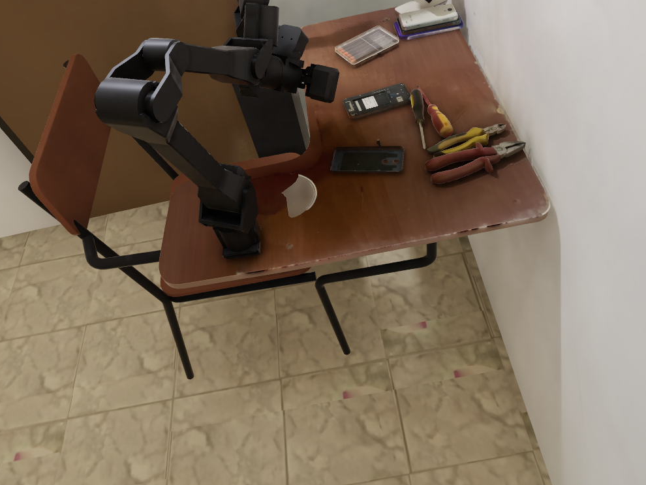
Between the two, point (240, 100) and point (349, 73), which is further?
point (240, 100)

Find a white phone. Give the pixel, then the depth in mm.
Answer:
[412,19], 1241 mm

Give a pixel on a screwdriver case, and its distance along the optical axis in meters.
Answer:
(367,47), 1.226 meters

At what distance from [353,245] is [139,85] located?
441mm

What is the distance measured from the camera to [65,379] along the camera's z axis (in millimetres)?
1635

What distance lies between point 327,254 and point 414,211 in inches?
6.88

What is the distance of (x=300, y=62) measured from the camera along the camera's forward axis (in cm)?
94.2

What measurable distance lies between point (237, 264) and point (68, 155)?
42.7 cm

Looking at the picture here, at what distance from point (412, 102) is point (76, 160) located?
0.695 meters

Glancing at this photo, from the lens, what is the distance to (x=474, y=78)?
1124 mm

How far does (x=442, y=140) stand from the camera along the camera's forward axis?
1.026 m

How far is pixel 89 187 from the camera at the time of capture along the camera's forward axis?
1109mm

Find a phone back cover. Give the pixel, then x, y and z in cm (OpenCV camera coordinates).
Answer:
(343, 159), at (4.1, -16.5, 103.6)

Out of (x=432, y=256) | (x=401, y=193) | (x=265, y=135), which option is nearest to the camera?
(x=401, y=193)

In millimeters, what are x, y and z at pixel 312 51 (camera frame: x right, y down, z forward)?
(-24, -472, 1286)

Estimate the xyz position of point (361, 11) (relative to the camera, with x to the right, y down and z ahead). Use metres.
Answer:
(0.116, -0.689, 1.545)

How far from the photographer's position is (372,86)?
116.4 centimetres

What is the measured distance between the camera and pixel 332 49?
1276 millimetres

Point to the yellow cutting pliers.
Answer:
(482, 139)

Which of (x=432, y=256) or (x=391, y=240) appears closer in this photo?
(x=391, y=240)

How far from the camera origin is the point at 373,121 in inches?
43.04
